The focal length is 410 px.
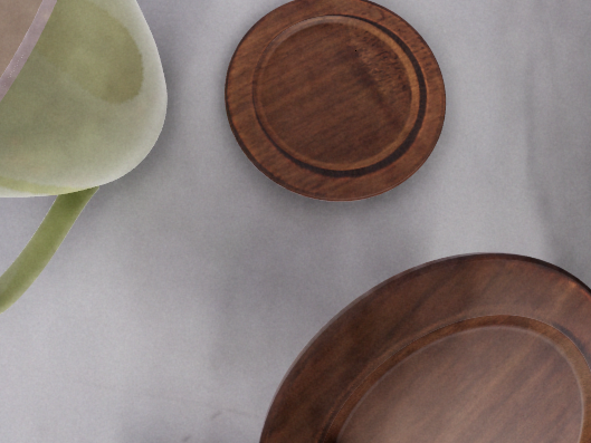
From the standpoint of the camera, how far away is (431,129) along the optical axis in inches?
6.09

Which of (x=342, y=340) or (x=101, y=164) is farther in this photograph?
(x=101, y=164)

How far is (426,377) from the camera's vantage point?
0.234 feet

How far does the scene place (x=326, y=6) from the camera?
0.511ft

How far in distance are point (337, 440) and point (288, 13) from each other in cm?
15.6

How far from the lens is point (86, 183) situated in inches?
4.78

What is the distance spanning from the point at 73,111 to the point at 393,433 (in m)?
0.099

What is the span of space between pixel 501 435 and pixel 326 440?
0.039m

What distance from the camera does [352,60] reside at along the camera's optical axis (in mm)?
157

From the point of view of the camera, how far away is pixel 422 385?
0.071 metres

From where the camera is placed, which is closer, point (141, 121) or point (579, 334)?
point (579, 334)

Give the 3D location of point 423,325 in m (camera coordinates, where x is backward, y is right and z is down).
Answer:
(-0.070, 0.023, 0.019)

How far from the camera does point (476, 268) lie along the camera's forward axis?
7.0 cm

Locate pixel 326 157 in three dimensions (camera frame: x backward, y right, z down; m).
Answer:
(-0.157, 0.012, -0.025)

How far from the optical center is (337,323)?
0.229 ft

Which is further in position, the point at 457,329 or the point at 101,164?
the point at 101,164
